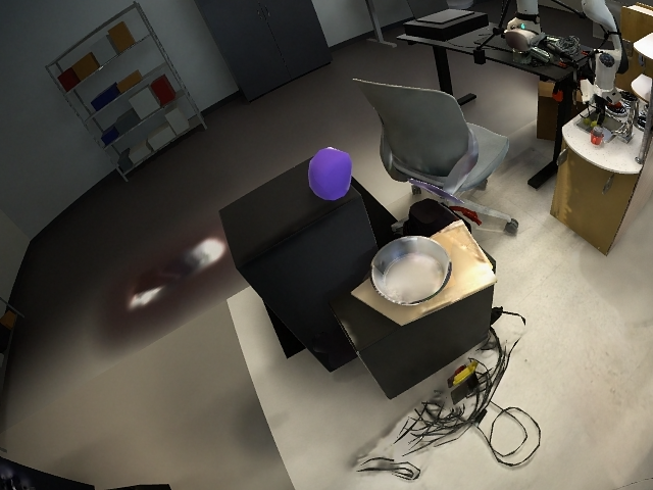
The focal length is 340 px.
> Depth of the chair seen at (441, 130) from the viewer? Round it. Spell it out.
one hundred ten centimetres
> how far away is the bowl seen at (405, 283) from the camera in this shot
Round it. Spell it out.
ninety-two centimetres
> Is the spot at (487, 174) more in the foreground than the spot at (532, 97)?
yes
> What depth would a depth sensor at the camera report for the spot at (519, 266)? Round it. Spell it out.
one hundred forty centimetres
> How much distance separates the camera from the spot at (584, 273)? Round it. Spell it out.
one hundred twenty-five centimetres
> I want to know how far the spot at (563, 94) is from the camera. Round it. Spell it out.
one hundred thirty-two centimetres
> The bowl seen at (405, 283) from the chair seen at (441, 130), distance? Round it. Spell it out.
fifty-seven centimetres
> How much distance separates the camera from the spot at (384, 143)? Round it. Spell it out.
one hundred forty centimetres
